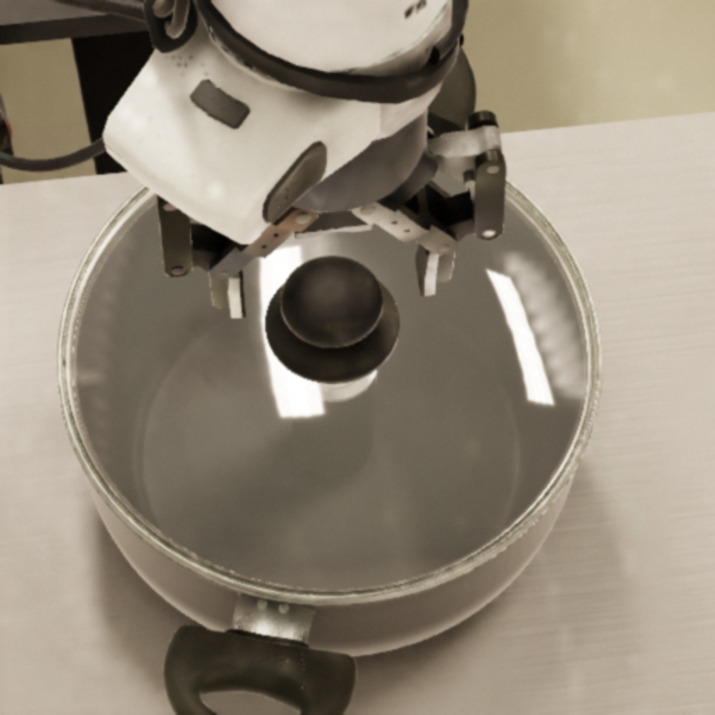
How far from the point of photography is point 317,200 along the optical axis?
0.738 metres

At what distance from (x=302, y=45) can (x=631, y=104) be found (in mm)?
1616

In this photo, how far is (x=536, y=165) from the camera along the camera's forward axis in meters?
1.087

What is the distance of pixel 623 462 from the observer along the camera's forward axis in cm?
100.4

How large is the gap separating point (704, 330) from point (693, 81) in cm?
124.9

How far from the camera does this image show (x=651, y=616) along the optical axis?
966 mm

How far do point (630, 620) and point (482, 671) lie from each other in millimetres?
76

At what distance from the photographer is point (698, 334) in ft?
3.409

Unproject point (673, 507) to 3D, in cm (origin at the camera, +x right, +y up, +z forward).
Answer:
(15.5, -7.4, 99.3)

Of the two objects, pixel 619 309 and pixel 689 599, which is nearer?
pixel 689 599

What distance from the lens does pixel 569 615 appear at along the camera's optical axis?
0.966 metres

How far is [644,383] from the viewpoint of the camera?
3.364 ft

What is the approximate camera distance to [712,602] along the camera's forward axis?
0.969m

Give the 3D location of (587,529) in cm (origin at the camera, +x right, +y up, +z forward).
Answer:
(11.2, -8.4, 98.7)

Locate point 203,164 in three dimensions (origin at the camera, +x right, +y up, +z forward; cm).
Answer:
(-5.1, 6.4, 66.7)

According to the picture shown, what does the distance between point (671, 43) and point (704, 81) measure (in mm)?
61

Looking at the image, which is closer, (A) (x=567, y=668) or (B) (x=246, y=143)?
(B) (x=246, y=143)

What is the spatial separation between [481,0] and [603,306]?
129.9cm

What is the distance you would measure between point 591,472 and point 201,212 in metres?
0.386

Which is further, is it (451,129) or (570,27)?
(570,27)

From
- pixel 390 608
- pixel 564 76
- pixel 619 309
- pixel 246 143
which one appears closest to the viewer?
pixel 246 143

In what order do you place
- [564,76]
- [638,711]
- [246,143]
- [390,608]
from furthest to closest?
[564,76], [638,711], [390,608], [246,143]

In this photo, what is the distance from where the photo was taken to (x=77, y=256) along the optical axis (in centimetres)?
105.7
